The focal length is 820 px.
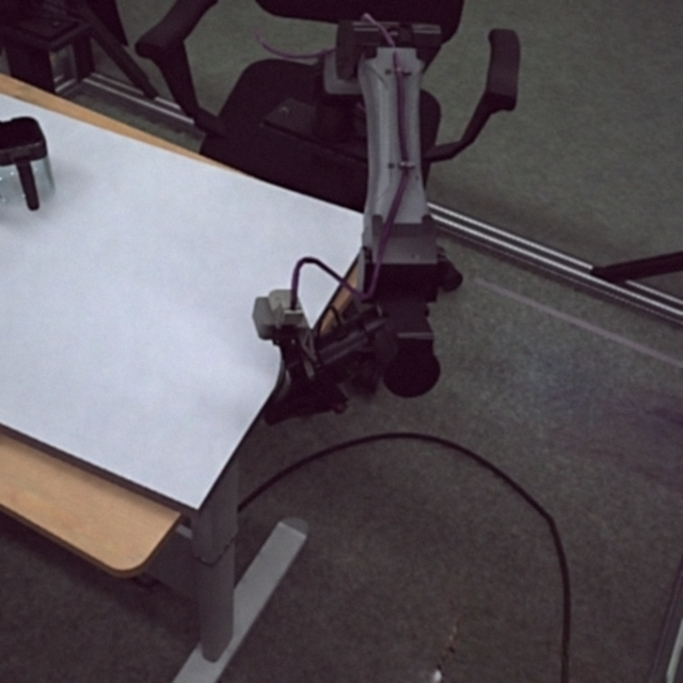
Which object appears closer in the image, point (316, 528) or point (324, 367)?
point (324, 367)

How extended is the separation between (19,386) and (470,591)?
943 mm

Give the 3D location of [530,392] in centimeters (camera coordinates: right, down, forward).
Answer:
(42.7, 11.4, 184.7)

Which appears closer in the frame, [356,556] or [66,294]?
[66,294]

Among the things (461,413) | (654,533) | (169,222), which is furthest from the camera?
(461,413)

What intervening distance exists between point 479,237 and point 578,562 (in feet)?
3.00

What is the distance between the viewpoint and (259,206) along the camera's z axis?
1145 millimetres

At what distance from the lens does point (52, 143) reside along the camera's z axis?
1.20m

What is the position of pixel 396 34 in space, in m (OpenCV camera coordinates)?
(0.060, -0.332, 0.886)

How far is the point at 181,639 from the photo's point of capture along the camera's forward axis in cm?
139.4

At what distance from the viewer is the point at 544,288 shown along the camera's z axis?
2086 mm

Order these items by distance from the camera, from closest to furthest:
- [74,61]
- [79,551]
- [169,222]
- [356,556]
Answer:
[79,551] < [169,222] < [356,556] < [74,61]

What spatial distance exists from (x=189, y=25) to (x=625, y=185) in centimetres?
145.9

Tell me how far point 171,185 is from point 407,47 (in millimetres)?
451

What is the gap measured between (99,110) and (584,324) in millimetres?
1517

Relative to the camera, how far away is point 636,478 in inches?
67.50

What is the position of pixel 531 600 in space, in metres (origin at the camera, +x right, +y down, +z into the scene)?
(0.351, 0.476, 1.506)

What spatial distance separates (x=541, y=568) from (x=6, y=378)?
41.98 inches

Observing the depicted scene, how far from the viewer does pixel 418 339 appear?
0.78 metres

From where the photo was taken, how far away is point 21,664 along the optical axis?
1.34m

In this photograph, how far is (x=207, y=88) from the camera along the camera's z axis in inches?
100.79

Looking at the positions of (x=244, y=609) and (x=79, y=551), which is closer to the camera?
(x=79, y=551)

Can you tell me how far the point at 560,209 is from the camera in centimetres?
231.6
